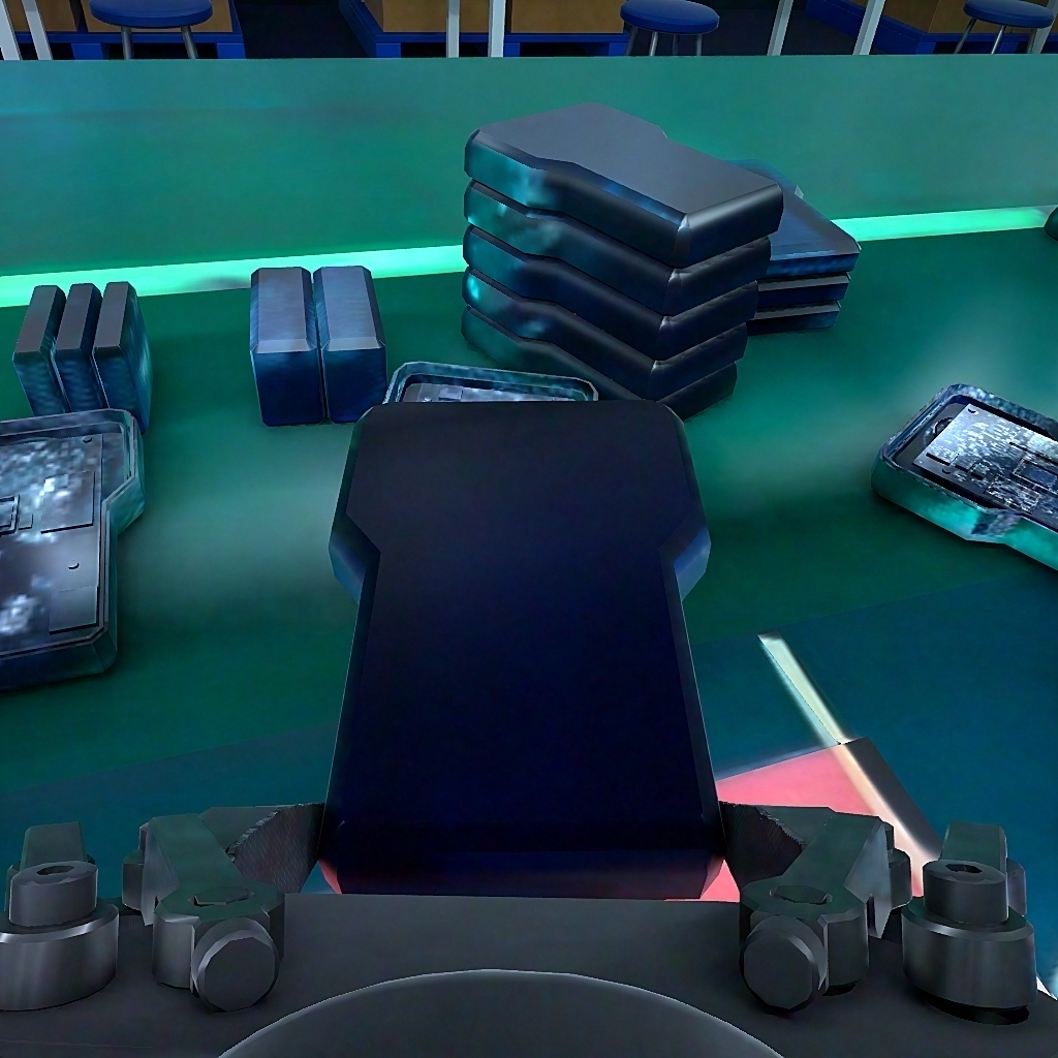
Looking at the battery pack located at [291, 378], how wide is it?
0.032 m
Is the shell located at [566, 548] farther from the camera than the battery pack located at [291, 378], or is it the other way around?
The battery pack
